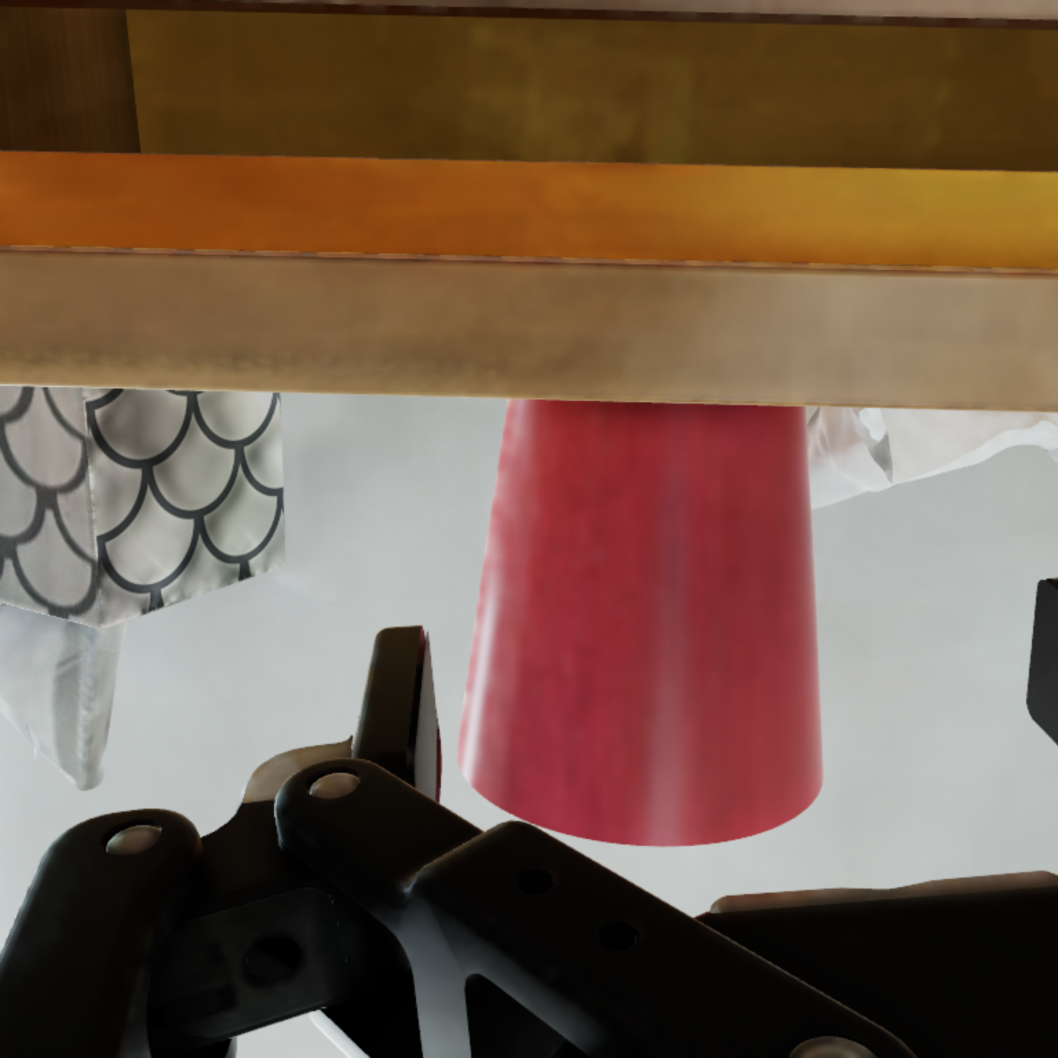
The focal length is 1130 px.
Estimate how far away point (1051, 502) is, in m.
0.705
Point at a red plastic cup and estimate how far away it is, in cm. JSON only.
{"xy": [609, 722], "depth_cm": 20.2}
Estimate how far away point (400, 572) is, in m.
0.708
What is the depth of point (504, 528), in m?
0.215
